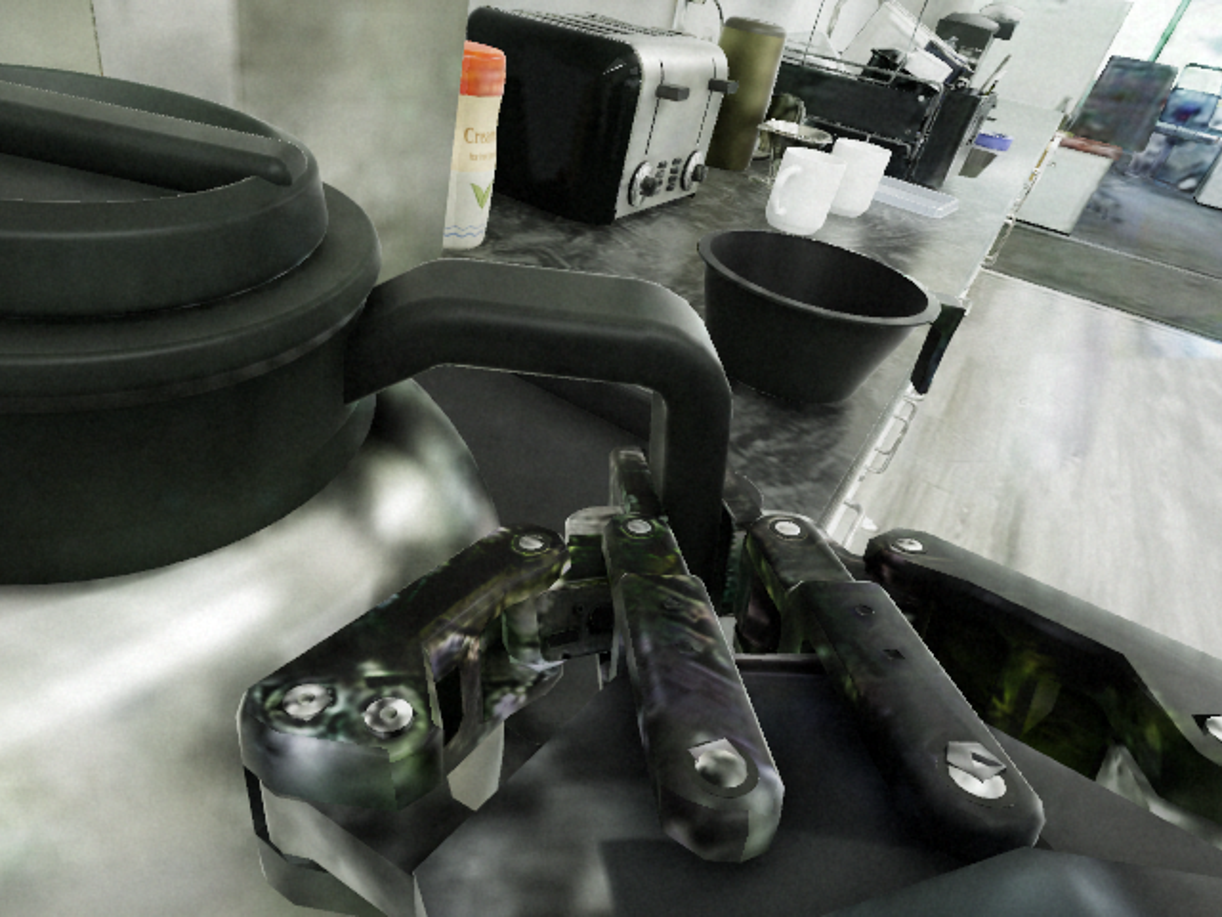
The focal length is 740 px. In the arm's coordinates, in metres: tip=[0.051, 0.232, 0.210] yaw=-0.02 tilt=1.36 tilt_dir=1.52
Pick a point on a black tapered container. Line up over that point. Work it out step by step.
Black tapered container: at (785, 302)
Where the gripper would land: (544, 837)
Offset right in the image ≈ 0.149 m
Offset up in the image ≈ 0.324 m
Image right, in the arm's axes = (cos(yaw), sin(yaw)) = (cos(-0.02), sin(-0.02)) = (1.000, -0.020)
Image up, in the arm's axes = (-sin(yaw), cos(yaw)) = (0.020, 1.000)
Move = offset right × image right + offset up × image up = 0.149 × (1.000, -0.020) + 0.324 × (0.020, 1.000) = (0.155, 0.321) m
Target = tip + move = (0.051, 0.232) + (0.155, 0.321) = (0.206, 0.553) m
Distance to move = √(0.155² + 0.321²) = 0.356 m
Lined up before moving (within 0.02 m)? 0.356 ≥ 0.02, so no
